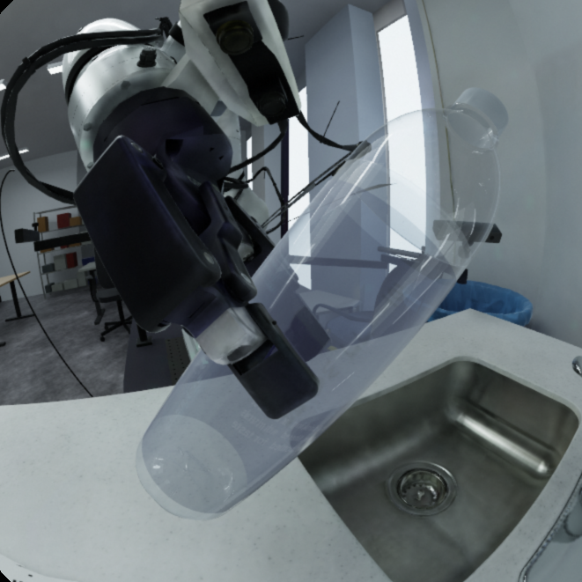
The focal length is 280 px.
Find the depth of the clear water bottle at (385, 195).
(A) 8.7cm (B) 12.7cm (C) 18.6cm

(A) 8.7cm

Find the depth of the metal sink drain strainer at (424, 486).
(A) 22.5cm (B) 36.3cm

(B) 36.3cm

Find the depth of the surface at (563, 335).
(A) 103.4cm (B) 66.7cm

(B) 66.7cm

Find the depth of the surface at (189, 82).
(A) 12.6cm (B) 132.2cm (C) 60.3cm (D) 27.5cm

(A) 12.6cm

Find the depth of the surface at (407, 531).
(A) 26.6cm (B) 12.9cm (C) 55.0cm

(A) 26.6cm

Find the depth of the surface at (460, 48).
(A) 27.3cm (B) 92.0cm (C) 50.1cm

(B) 92.0cm

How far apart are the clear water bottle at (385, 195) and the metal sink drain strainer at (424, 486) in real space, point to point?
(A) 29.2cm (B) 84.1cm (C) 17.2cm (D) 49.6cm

(D) 49.6cm

